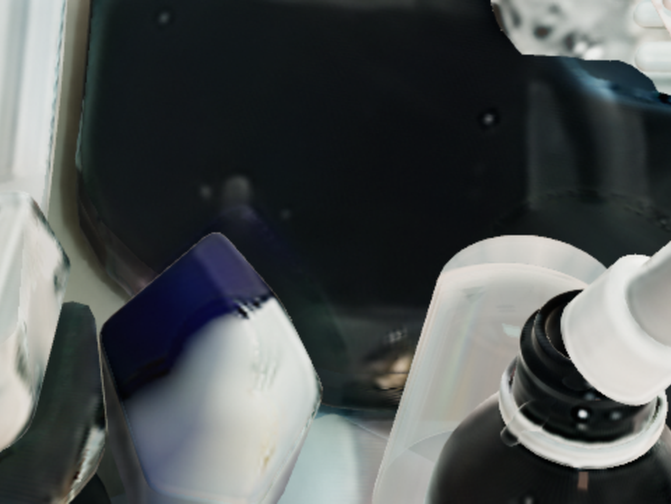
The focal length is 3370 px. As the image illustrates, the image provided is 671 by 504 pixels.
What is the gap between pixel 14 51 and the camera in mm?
720

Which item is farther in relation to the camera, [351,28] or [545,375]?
[351,28]

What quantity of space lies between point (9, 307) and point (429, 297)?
0.381 ft

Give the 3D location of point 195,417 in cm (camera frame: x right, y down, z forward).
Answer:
(-2.8, 3.3, 66.2)

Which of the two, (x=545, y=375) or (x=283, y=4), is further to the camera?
(x=283, y=4)

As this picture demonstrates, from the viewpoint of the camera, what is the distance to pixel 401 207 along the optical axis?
0.731m

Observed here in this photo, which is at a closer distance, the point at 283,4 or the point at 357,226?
the point at 357,226

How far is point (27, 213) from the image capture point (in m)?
0.663

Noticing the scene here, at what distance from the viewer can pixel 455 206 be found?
731 millimetres

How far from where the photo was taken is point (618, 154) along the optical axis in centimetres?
74.9

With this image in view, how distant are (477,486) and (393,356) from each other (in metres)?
0.102

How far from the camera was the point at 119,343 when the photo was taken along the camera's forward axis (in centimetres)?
67.2

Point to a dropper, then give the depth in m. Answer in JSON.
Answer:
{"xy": [659, 328], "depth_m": 0.563}

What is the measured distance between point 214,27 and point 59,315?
0.114 m

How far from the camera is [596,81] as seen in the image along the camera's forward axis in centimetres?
76.6

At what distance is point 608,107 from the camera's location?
0.760 meters

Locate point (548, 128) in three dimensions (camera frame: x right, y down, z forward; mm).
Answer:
(48, -28, 752)

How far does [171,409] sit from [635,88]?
0.520 ft
